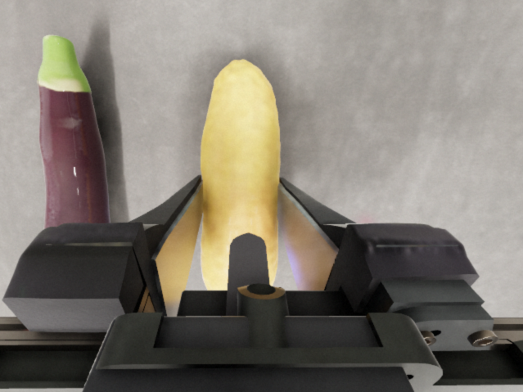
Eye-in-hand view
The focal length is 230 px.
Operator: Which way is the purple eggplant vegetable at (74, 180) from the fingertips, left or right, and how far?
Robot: Just about 10.2 cm left.
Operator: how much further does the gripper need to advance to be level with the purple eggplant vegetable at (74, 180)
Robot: Still 0.5 cm.
